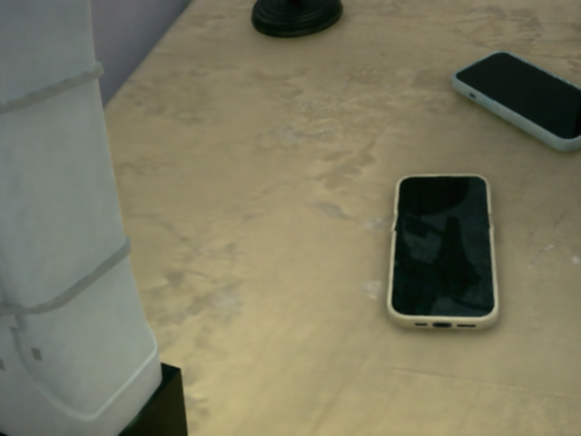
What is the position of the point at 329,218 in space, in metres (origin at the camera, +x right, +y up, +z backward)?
(0.032, 0.000, -0.555)

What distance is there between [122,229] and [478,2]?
2.182ft

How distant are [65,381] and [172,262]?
12.10 inches

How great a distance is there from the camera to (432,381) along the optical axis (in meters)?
0.429

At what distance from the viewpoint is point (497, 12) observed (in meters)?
0.769

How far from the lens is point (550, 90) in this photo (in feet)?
2.038

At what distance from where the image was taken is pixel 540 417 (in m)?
0.400

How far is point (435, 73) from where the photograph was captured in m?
0.694

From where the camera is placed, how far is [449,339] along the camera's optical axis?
1.479 feet

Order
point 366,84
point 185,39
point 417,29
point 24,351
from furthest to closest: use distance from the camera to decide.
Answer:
point 185,39
point 417,29
point 366,84
point 24,351

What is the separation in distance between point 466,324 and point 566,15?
18.17 inches

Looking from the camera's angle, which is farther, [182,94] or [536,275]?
[182,94]

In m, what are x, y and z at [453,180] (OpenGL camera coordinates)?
(0.134, 0.031, -0.546)

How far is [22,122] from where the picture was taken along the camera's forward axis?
0.656 feet

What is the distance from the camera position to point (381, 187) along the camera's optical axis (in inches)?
22.60

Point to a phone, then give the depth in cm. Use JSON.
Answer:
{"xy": [433, 217], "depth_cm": 51.9}

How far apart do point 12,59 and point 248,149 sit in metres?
0.452

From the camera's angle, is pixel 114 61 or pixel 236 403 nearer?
pixel 236 403
